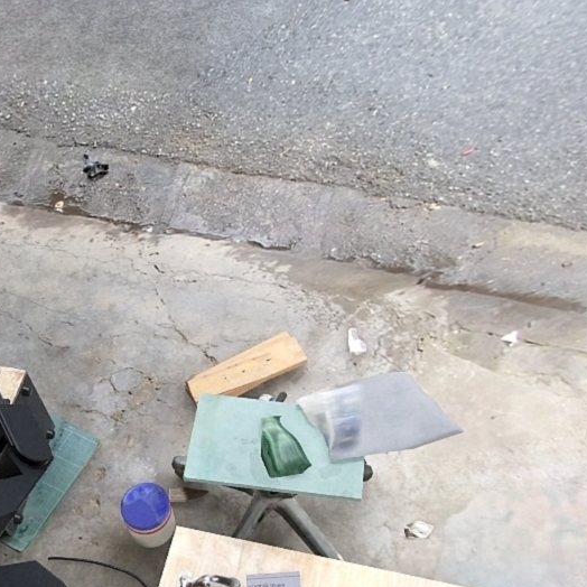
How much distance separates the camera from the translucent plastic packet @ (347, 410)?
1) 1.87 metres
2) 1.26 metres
1) 1.87 metres
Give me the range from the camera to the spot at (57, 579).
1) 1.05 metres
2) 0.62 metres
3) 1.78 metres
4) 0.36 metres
3) 1.78 metres
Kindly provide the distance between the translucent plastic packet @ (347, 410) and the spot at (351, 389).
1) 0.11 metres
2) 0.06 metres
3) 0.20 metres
2) 0.06 metres
